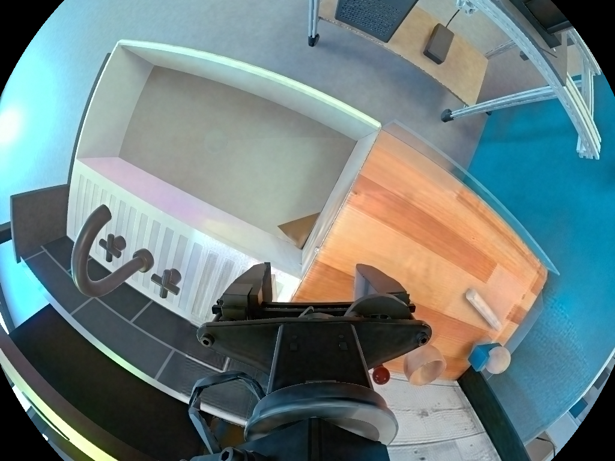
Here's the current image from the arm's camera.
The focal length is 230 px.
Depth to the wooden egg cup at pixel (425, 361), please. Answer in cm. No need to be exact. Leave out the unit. 19
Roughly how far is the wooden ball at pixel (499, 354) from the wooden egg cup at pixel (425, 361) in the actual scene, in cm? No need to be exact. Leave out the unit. 15
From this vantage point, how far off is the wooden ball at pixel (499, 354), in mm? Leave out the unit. 207
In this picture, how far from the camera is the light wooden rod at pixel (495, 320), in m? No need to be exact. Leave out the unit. 0.23
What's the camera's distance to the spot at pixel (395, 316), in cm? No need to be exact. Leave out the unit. 9
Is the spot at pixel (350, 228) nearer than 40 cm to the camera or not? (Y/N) Y.
